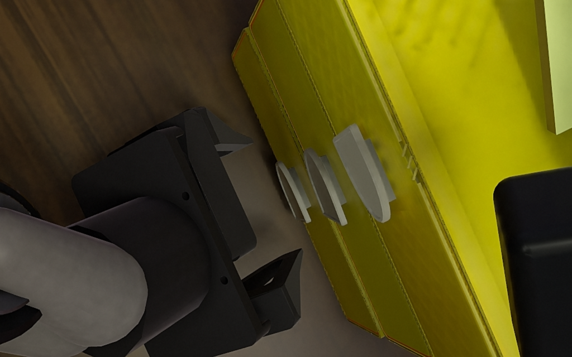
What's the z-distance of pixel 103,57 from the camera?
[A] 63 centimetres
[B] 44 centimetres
B
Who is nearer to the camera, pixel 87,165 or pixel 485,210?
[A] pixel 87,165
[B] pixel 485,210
B
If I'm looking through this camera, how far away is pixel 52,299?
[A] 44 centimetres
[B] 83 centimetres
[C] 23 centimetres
C
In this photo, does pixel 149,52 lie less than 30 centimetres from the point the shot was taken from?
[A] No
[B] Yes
A
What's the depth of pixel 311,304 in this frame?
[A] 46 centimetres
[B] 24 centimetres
A
